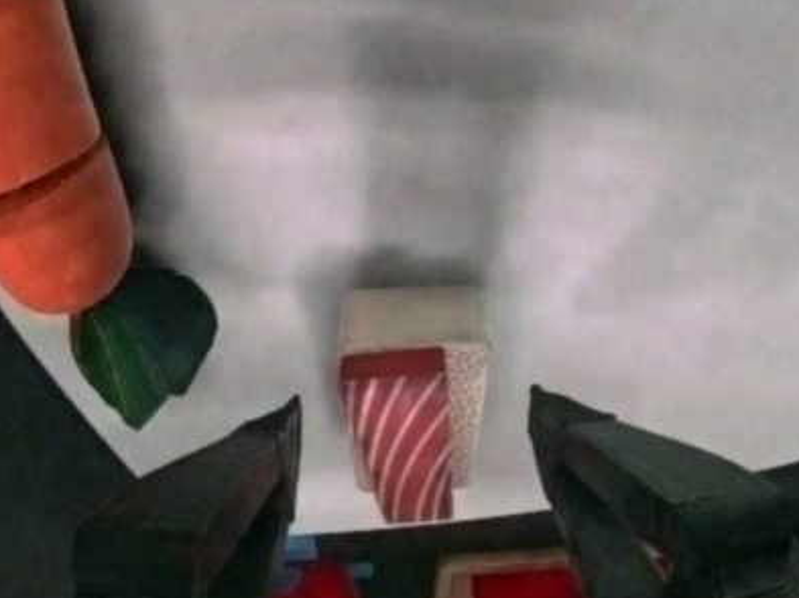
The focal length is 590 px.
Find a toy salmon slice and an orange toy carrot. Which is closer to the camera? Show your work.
Toy salmon slice: pixel (375, 401), depth: about 14.3 cm
Orange toy carrot: pixel (68, 210), depth: about 10.1 cm
Compare the depths: 10.1 < 14.3
Closer to the camera: orange toy carrot
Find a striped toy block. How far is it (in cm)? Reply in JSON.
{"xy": [440, 310], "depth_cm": 15.3}
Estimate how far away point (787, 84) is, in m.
0.12
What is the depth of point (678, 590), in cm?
7.3
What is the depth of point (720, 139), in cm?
12.9
